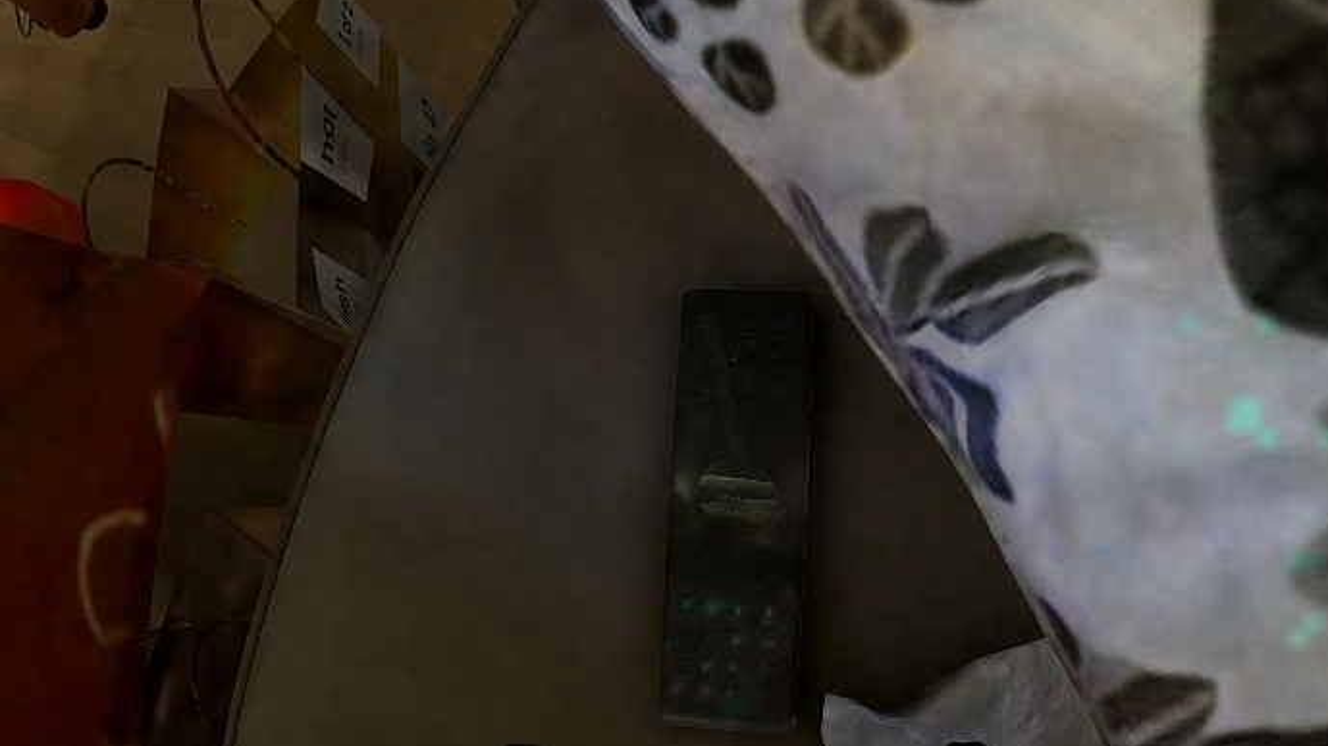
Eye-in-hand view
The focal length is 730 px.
I'm curious how wide the black remote at (737,361) is. In m, please. Leave out the unit. 0.051
From the camera's point of view, is the black remote at (737,361) or the paper bag at (290,157) farther away? paper bag
Report the longest visible dimension of the black remote at (737,361). In m, please. Leave out the unit. 0.167
